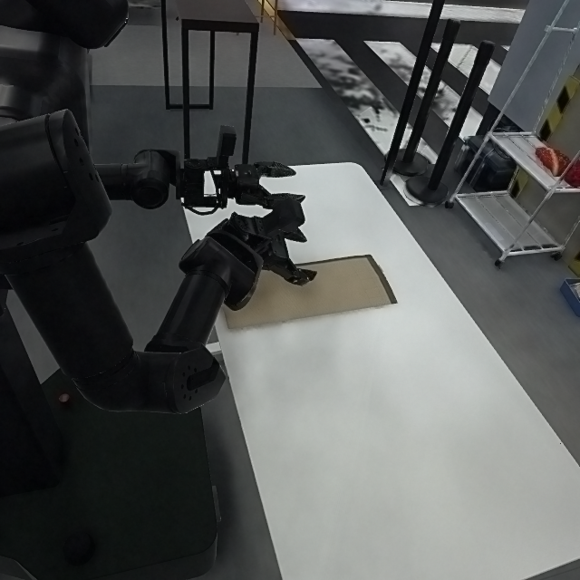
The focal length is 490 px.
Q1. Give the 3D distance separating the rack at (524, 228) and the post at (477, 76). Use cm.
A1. about 83 cm

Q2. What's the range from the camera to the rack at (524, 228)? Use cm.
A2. about 243 cm

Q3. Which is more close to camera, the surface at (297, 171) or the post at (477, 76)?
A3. the surface at (297, 171)

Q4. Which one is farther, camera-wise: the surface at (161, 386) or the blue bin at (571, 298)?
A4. the blue bin at (571, 298)

